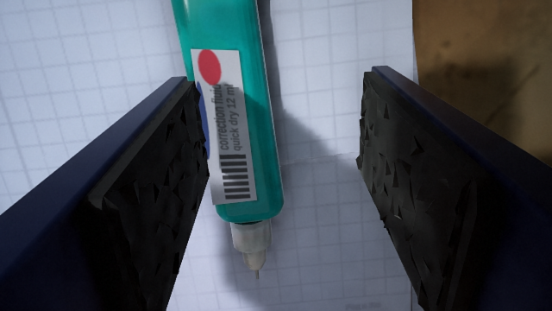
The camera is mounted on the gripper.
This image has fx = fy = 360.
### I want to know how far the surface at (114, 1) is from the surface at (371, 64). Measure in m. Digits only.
0.080

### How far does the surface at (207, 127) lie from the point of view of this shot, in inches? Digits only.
4.1

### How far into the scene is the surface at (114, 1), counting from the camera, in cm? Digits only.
10.6

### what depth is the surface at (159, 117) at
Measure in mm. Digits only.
60

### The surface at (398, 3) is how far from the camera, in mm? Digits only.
106

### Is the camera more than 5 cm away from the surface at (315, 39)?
Yes.

